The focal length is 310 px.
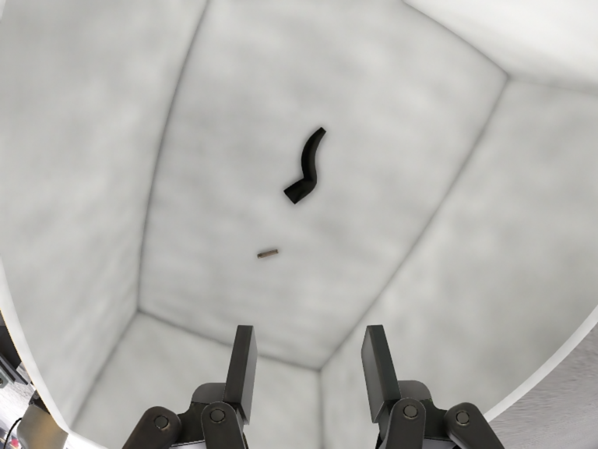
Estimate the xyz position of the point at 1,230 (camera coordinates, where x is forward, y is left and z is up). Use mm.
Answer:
(134, 197, -4)

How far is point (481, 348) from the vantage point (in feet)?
0.841

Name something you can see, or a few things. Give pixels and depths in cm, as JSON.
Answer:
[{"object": "bent dark strip", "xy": [307, 160], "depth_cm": 39.2}]

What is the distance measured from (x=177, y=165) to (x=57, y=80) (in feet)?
0.870

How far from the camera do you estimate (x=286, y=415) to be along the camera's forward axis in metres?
0.490

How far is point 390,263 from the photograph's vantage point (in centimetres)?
47.6

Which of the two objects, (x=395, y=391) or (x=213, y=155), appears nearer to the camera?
(x=395, y=391)

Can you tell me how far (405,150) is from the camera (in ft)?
1.282

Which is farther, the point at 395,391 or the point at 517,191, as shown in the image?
the point at 517,191

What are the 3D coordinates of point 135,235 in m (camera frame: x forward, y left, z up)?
(0.424, 0.252, -0.017)

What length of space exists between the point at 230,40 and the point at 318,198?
0.245m

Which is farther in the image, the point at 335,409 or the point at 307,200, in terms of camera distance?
the point at 335,409

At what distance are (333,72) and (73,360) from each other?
0.498 meters

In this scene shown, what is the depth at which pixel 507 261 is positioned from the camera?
0.267m

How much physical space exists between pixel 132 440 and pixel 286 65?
15.07 inches

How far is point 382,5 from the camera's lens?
0.988ft

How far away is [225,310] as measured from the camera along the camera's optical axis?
53.2 centimetres

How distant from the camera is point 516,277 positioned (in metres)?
0.247
